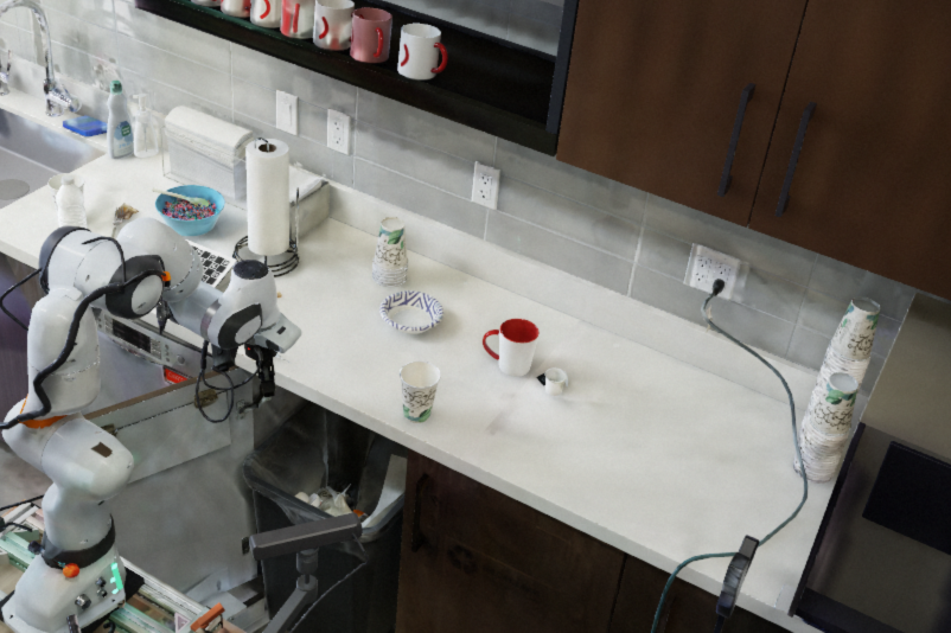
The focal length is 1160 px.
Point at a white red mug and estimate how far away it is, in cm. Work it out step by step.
Position in the image: (516, 351)
Endpoints: (501, 371), (515, 318)
Apparent span = √((515 - 501)² + (371 - 318)²) = 55 px
Physical span ≈ 12.4 cm
Depth = focal length · physical span / apparent span = 1160 · 12.4 / 55 = 261.5 cm
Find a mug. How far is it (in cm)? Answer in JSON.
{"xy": [339, 29], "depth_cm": 245.3}
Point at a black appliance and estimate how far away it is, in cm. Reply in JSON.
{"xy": [911, 515], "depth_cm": 200.0}
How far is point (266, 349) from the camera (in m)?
2.372
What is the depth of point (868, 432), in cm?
197.6
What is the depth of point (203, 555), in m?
2.909
